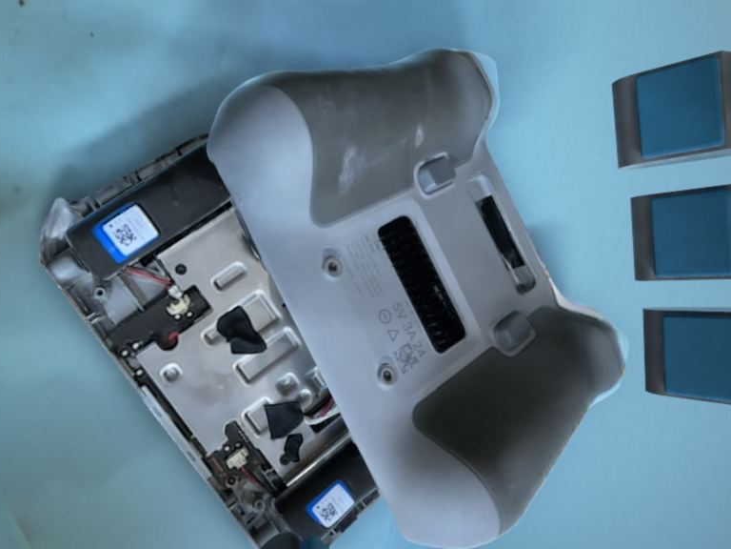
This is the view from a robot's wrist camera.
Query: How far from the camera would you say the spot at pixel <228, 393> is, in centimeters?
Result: 19.4
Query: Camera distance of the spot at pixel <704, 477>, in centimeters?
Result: 28.3
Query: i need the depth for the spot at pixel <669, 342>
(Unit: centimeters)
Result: 15.4
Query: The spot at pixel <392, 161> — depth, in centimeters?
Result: 19.0
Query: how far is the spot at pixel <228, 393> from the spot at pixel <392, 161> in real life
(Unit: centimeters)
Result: 10.1
